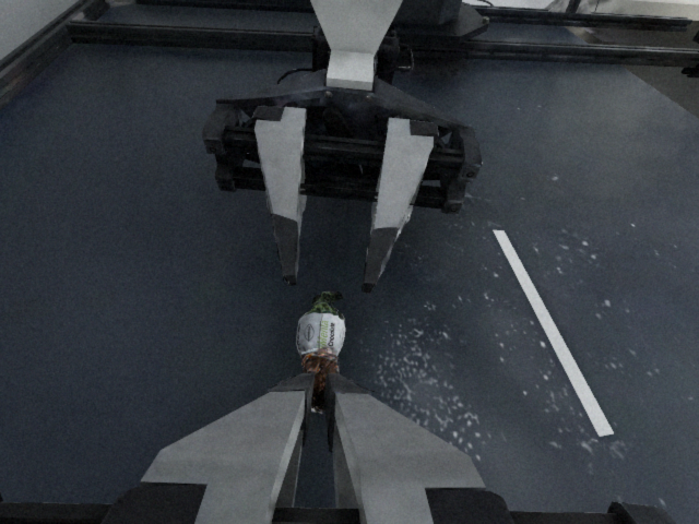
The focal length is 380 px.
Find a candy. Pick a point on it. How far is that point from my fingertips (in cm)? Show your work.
Where the fingertips would meet: pixel (318, 392), depth ≈ 15.4 cm
Candy: pixel (309, 321), depth ≈ 16.7 cm
Ahead = object depth - fingertip depth = 16.7 - 15.4 = 1.3 cm
Right of the fingertips ≈ -0.5 cm
Down from the fingertips ≈ -2.7 cm
Total distance = √(ahead² + right² + down²) = √(1.3² + (-0.5)² + (-2.7)²) = 3.0 cm
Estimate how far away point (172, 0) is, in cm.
58.0
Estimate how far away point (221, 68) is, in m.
0.445
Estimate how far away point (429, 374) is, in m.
0.202
